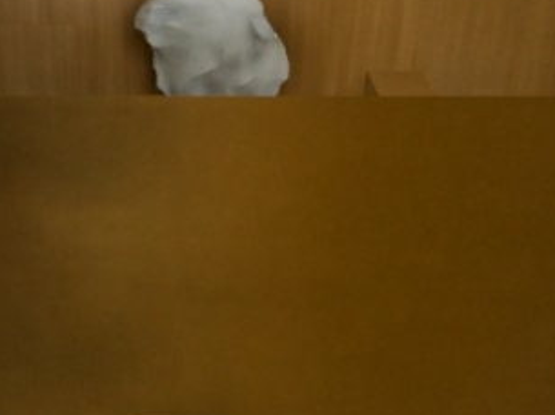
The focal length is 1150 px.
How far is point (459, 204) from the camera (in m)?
0.19
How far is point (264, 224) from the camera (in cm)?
18.1
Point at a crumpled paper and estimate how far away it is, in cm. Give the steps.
Location: (181, 24)
Endpoints: (145, 40), (279, 40)
Size in the image = 279 - 145 = 134 px
True size ~ 10.0 cm
Distance = focal length * true size / size in the image = 1150 * 10.0 / 134 = 85.8 cm
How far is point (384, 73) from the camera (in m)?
0.90
